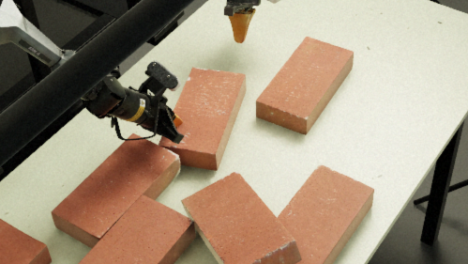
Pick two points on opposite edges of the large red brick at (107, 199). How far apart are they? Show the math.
Actual size ~ 24.6 cm
Opposite edges: (70, 236), (163, 147)
Size in the image = sqrt((163 - 70)**2 + (236 - 147)**2) = 129 px
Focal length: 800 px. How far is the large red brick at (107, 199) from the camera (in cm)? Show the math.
Depth = focal length * actual size / size in the image = 800 * 24.6 / 129 = 152.6 cm
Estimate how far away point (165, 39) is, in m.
1.895
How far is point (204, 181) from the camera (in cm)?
157.9
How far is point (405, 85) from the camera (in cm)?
176.5
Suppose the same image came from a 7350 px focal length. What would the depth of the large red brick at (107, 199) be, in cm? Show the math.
Depth = focal length * actual size / size in the image = 7350 * 24.6 / 129 = 1401.6 cm
